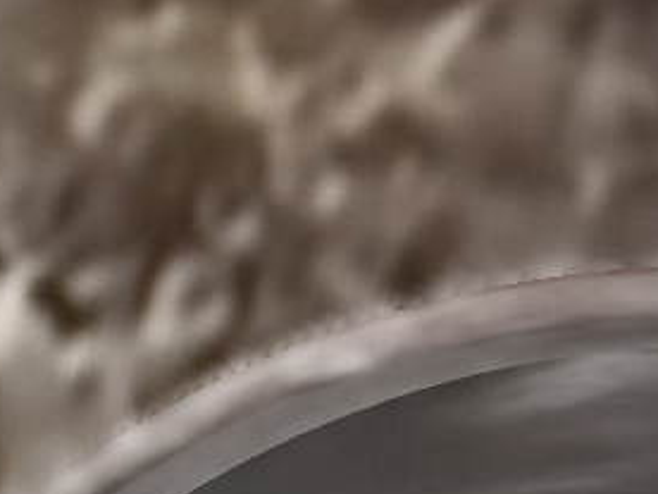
How far back from the lens is the spot at pixel <411, 184>?
[A] 37.8 centimeters
[B] 19.1 centimeters
Answer:
[A]
How far away from the viewer does the spot at pixel <418, 247> sit?
[A] 8.1 centimeters
[B] 81.0 centimeters
[C] 17.5 centimeters
[D] 37.7 centimeters
Answer:
[D]
What's the spatial distance between the spot at pixel <382, 409> and the spot at pixel <411, 184>?
[A] 9.5 centimeters
[B] 4.5 centimeters
[C] 2.1 centimeters
Answer:
[B]
Work out how far the spot at pixel <382, 409> is from the camera's viewpoint.
[A] 41.8 centimeters
[B] 17.1 centimeters
[C] 26.8 centimeters
[D] 65.2 centimeters
Answer:
[A]
How far from the spot at pixel <53, 390> is the spot at pixel <418, 247>?
[A] 3.2 centimeters
[B] 1.8 centimeters
Answer:
[A]
